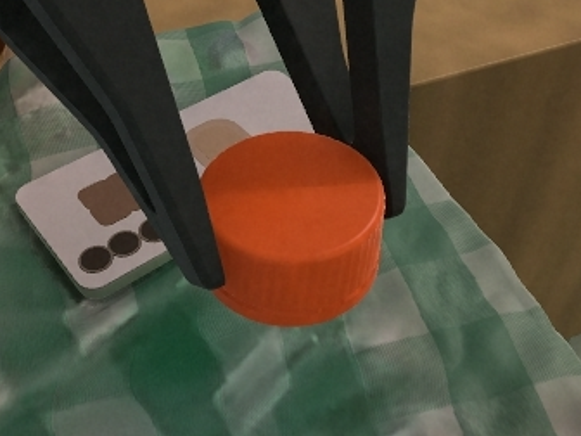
Please tell me the depth of the point at x=230, y=386 as seen from the camera. Report lengths in cm. Round it.
About 28 cm.

What depth would a depth sensor at the camera report for the point at x=38, y=241, in cm? Round it.
About 33 cm.

Now determine: the point at x=403, y=291 or the point at x=199, y=203, which is farther from the camera?
The point at x=403, y=291.

I'm trying to tell which is farther from the camera, the point at x=30, y=220 or the point at x=63, y=45.
The point at x=30, y=220.

How long would a straight line from the point at x=403, y=291 to the point at x=199, y=203 be, in cm? Round it.
About 22 cm.

What's the camera depth reading for the point at x=159, y=185, in cm? Round it.
About 11 cm.

Distance between the point at x=159, y=185 and the point at x=230, y=386 please
Report lengths in cm. Round it.
About 18 cm.

